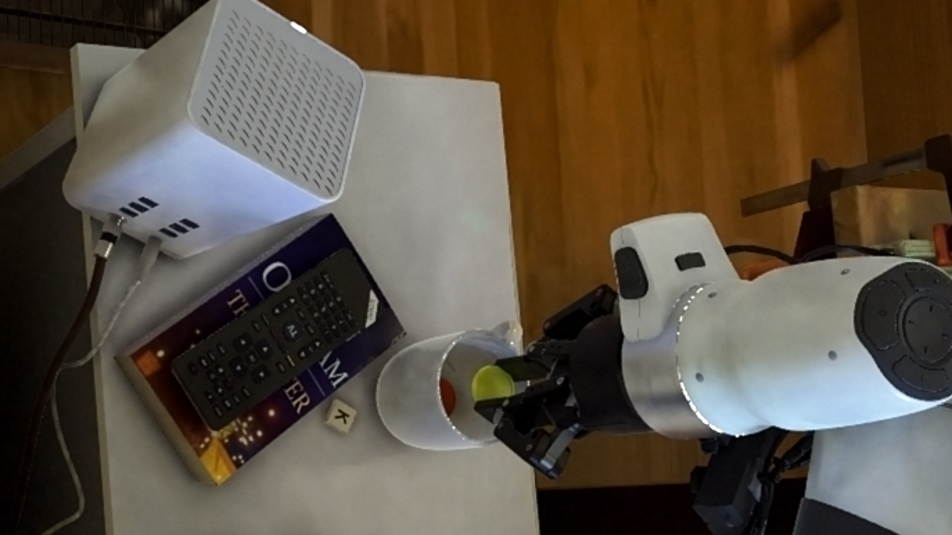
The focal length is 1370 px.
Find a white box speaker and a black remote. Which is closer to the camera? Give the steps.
White box speaker: at (168, 137), depth ≈ 75.7 cm
Black remote: at (244, 348), depth ≈ 91.0 cm
Depths: 75.7 < 91.0
Closer: white box speaker
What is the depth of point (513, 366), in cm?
94.5
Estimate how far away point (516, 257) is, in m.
1.903
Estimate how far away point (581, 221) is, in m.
1.975
